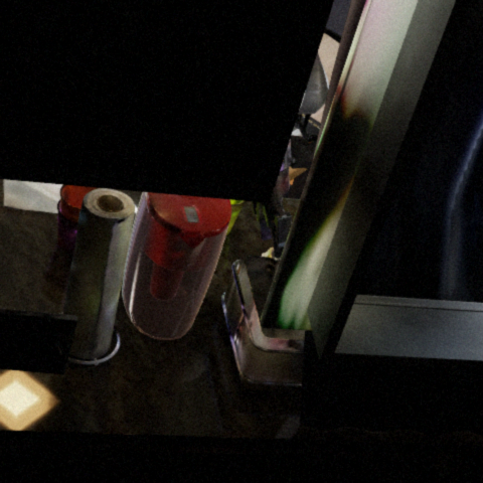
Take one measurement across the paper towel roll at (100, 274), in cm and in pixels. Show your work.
Real size ≈ 8.3 cm
Edge pixels: (70, 269), (122, 278)
Apparent size = √((122 - 70)² + (278 - 269)²) = 53 px
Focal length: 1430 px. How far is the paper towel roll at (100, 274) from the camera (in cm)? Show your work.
Depth = focal length × real size / apparent size = 1430 × 8.3 / 53 = 223.9 cm
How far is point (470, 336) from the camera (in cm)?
214.5
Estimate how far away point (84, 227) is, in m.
2.20
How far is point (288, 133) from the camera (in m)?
1.89
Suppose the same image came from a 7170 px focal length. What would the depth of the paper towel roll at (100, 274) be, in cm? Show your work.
Depth = focal length × real size / apparent size = 7170 × 8.3 / 53 = 1122.8 cm
